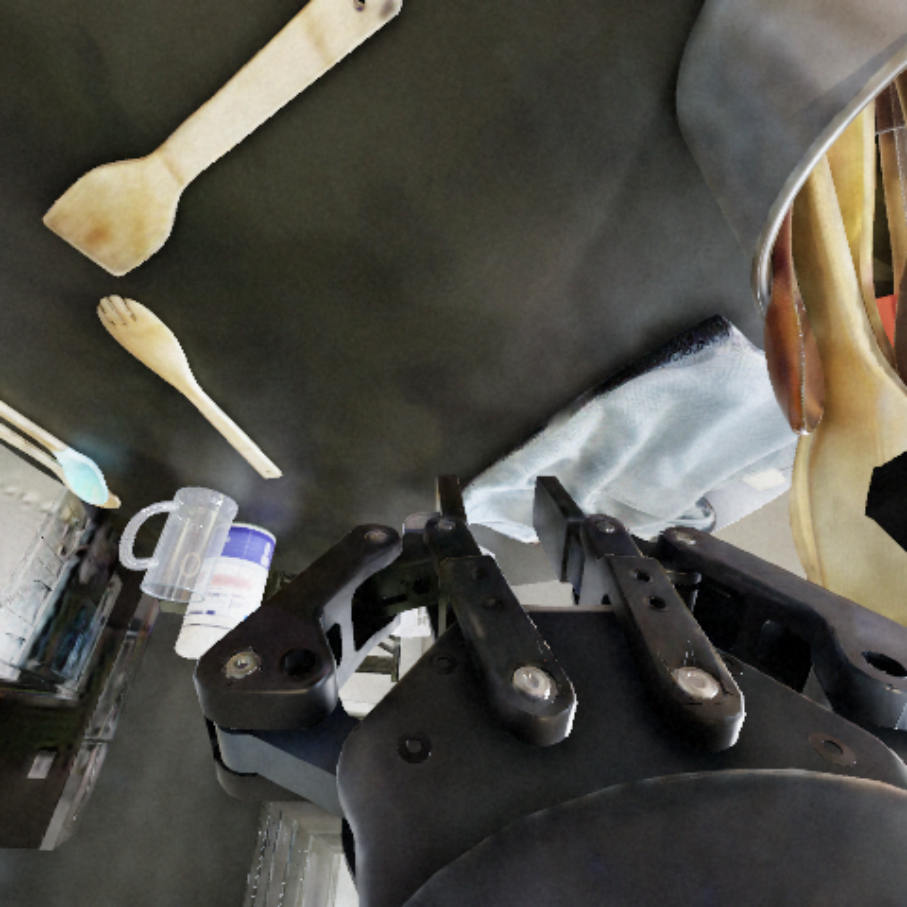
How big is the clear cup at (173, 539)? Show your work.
Actual size ~ 16.5 cm
Endpoints: (153, 597), (192, 487)
Size in the image = sqrt((192 - 153)**2 + (597 - 487)**2) = 117 px
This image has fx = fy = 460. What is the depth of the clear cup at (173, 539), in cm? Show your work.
Depth = focal length * actual size / size in the image = 460 * 16.5 / 117 = 64.9 cm
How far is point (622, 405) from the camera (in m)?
0.443
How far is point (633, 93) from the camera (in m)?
0.260
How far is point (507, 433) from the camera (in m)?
0.530
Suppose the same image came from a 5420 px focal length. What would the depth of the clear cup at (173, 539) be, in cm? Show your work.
Depth = focal length * actual size / size in the image = 5420 * 16.5 / 117 = 764.4 cm
